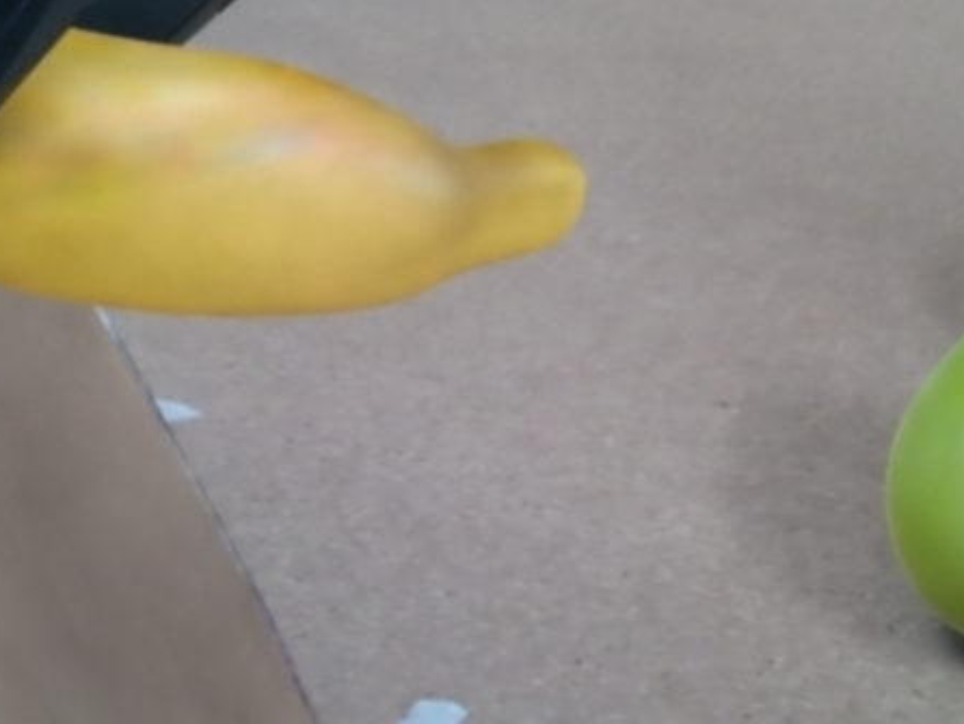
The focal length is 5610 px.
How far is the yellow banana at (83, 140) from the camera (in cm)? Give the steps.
True span: about 3.9 cm
Opposite edges: (45, 295), (110, 37)
Span in pixels = sqrt((110 - 45)^2 + (295 - 37)^2) = 266 px
Depth = focal length * true span / span in pixels = 5610 * 3.9 / 266 = 82.3 cm
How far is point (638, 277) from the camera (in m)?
1.188
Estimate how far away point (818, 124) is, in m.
1.274
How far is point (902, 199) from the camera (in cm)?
123.5
